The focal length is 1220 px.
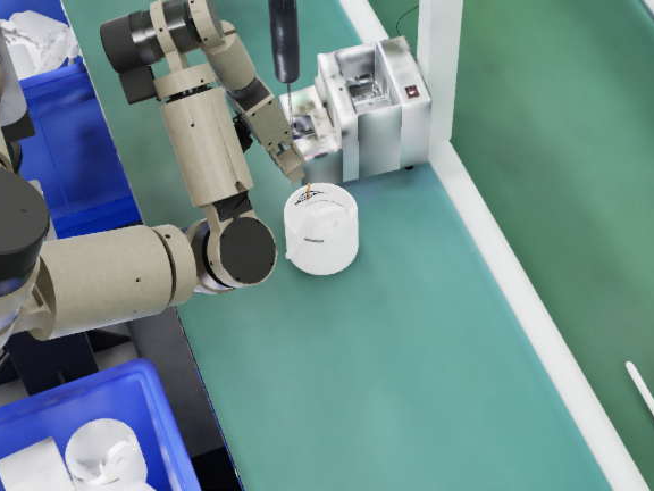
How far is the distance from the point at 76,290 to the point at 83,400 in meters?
0.460

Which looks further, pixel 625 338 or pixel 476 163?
pixel 476 163

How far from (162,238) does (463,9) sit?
2.785ft

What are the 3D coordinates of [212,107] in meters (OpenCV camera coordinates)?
(-0.120, -0.145, 1.286)

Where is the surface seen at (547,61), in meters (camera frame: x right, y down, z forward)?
(0.342, -0.284, 1.889)

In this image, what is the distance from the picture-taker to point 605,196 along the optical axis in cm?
173.8

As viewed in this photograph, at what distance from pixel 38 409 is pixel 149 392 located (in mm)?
147

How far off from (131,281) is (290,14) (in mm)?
418

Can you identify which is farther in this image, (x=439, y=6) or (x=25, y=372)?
(x=25, y=372)

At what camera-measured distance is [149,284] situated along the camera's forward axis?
49.97 inches

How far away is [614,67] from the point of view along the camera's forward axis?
187.9 cm

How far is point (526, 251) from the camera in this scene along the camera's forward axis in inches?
66.42

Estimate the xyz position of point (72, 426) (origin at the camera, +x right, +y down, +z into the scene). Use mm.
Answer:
(-348, 247, 1679)

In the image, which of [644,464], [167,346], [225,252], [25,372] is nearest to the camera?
[225,252]

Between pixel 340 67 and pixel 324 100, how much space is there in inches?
2.08

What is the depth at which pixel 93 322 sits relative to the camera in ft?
4.096

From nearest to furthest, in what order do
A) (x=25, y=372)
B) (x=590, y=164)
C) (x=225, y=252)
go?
(x=225, y=252)
(x=590, y=164)
(x=25, y=372)

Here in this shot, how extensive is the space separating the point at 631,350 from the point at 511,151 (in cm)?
36.1

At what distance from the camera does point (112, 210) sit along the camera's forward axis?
2245mm

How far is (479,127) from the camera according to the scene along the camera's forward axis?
1816mm

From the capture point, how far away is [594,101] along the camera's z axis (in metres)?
1.840

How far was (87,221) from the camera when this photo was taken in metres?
2.240

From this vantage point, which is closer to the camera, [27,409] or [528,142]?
[27,409]
